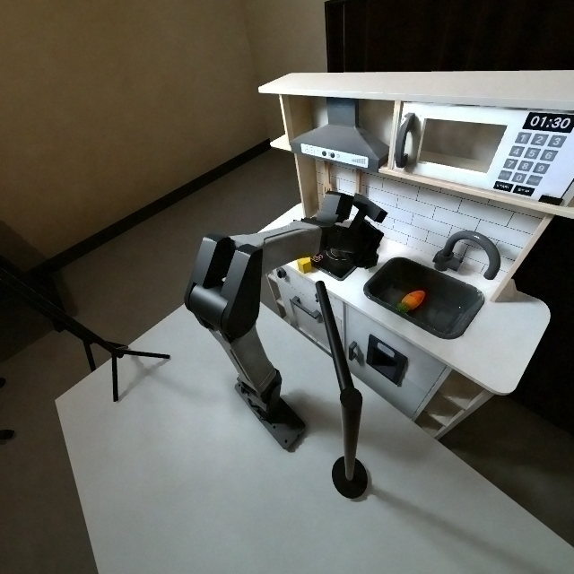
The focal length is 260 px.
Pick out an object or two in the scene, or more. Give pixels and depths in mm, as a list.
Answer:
- tap spout [493,256]: 532 mm

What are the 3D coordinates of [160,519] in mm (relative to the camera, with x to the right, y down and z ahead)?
(-264, 483, 536)

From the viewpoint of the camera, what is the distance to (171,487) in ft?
1.87

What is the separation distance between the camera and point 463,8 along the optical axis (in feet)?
2.92

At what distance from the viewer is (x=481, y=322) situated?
56.9cm

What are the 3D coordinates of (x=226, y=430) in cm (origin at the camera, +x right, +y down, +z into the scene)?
(-14.7, 34.9, 62.5)

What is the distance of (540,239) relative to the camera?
1.14 meters

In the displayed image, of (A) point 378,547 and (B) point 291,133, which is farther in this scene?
(B) point 291,133

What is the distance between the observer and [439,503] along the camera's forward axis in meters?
0.48

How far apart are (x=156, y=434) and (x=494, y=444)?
105.5 cm

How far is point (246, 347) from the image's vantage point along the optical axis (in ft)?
1.37

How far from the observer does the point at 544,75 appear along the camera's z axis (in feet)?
1.25

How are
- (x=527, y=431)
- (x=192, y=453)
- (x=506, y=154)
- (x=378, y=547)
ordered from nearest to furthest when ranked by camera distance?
(x=506, y=154) < (x=378, y=547) < (x=192, y=453) < (x=527, y=431)

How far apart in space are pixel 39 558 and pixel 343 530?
1.14 meters

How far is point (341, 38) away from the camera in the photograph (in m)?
1.21

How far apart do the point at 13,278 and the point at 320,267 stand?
675 millimetres

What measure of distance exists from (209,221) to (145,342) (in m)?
1.46

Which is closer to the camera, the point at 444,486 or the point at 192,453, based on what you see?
the point at 444,486
